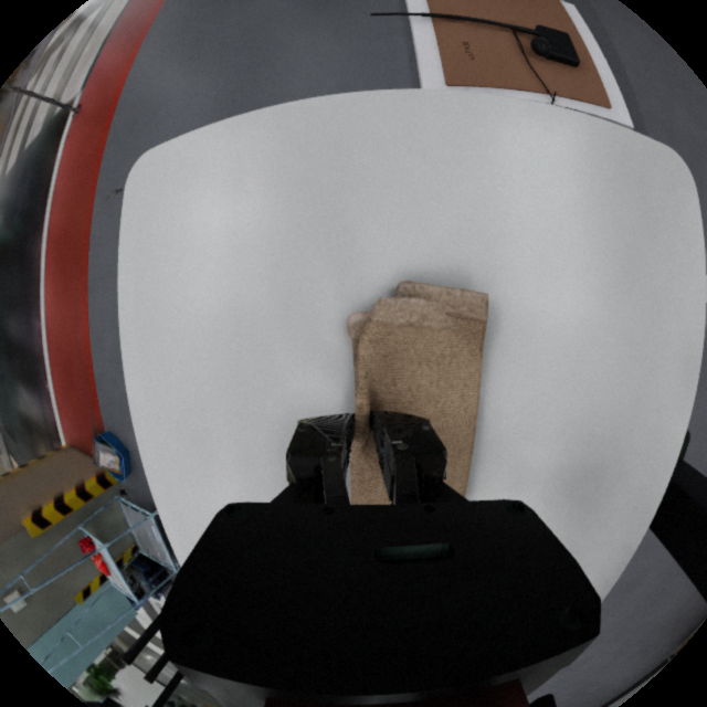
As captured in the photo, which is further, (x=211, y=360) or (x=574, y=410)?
(x=211, y=360)

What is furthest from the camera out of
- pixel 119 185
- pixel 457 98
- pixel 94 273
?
pixel 94 273

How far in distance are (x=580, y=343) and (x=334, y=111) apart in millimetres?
259

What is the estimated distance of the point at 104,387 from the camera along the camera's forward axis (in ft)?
4.50

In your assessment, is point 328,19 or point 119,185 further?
point 119,185

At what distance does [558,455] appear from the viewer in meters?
0.20

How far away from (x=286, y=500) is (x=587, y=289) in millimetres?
233

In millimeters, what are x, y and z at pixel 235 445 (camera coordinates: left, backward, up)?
(105, -251, -83)

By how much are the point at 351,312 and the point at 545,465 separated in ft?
0.65

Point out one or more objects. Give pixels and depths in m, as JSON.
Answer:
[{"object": "rack", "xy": [97, 544], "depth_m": 1.026}, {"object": "blue bin", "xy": [115, 445], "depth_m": 1.361}]

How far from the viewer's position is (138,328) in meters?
0.25

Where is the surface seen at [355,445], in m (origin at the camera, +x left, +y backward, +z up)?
(-0.001, -0.206, -0.064)

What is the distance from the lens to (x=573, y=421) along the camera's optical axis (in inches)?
7.57

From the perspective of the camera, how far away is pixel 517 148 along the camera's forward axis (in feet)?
0.55

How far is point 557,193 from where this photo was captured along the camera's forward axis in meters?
0.17

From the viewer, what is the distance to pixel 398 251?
198 mm

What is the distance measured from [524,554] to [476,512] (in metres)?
0.02

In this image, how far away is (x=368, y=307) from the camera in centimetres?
20.9
